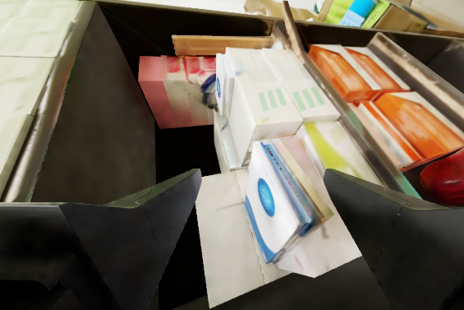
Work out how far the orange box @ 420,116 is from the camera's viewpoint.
34.6 centimetres, roughly.
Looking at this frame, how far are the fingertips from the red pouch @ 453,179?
40.8 centimetres in a straight line.
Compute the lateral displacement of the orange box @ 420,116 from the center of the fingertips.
Something like 36.3 centimetres to the right.
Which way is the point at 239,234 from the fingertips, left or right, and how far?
Best guess: 2.6 centimetres to the left.
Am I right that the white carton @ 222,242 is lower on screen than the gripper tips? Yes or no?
Yes.
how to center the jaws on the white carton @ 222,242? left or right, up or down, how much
About 5.1 centimetres to the left and 15.0 centimetres down.
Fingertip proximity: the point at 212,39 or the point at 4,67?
The point at 4,67 is the closer one.
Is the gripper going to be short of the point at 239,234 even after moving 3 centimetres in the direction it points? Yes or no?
yes
